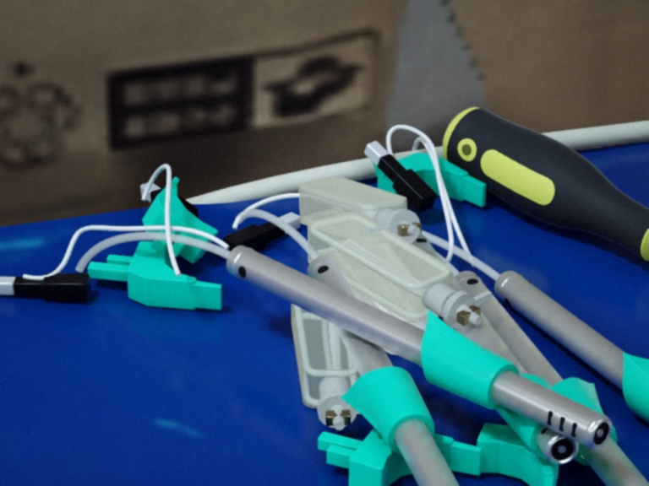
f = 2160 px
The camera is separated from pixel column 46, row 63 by 646 mm.
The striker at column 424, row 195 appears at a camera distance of 655 mm.
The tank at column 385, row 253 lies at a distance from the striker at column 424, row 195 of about 61 mm.
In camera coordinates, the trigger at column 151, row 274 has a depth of 616 mm.
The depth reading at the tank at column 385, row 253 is 598 mm.
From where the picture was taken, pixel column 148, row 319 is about 614 mm away.
